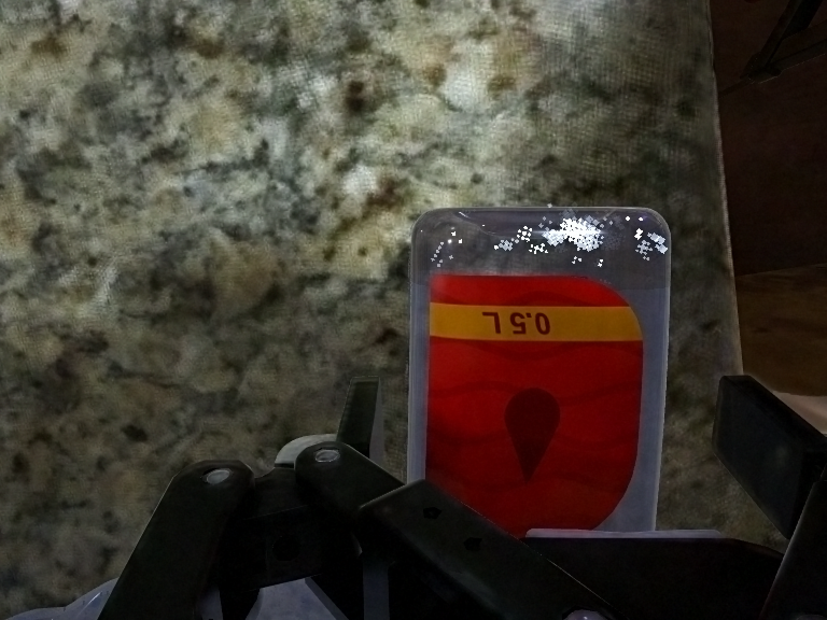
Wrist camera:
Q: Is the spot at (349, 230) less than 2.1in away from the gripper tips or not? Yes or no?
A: no
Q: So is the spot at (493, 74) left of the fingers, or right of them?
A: Left for the spot at (493, 74).
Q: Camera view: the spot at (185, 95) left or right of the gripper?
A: Left.
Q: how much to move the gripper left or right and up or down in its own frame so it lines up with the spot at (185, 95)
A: It's 10.6cm left and 7.9cm up.
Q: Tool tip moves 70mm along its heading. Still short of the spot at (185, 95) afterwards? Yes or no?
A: no
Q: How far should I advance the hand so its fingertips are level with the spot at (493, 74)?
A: Something like 4.7cm.
